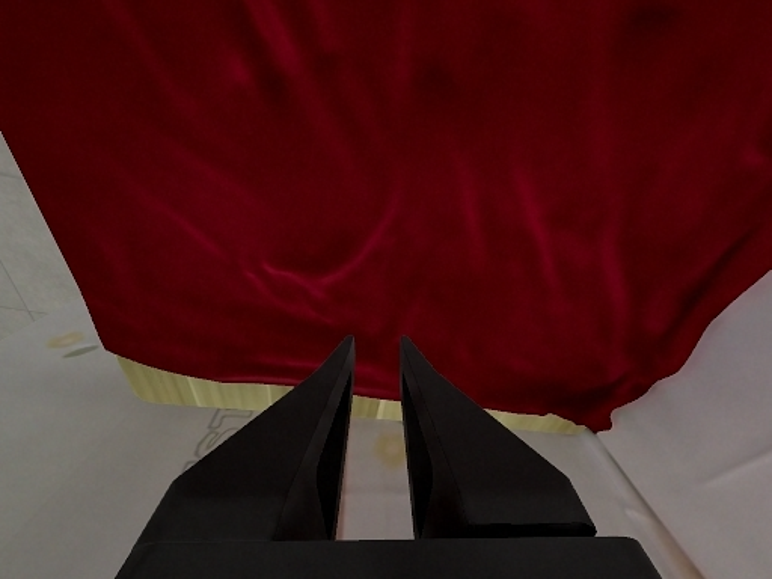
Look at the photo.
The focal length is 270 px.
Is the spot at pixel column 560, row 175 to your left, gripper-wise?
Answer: Nope.
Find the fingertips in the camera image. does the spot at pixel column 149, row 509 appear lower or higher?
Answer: Lower.
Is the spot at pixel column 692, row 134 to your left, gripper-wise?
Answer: Nope.
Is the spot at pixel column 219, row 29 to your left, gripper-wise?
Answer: Yep.
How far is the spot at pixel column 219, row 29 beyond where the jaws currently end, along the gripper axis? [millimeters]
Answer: 137 millimeters.
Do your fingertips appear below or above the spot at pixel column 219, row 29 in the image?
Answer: Below.
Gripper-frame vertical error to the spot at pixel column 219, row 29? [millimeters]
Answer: Up by 136 millimeters.
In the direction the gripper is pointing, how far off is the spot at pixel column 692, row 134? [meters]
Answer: 0.13 meters.
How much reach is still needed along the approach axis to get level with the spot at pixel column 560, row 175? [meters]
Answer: 0.13 meters.
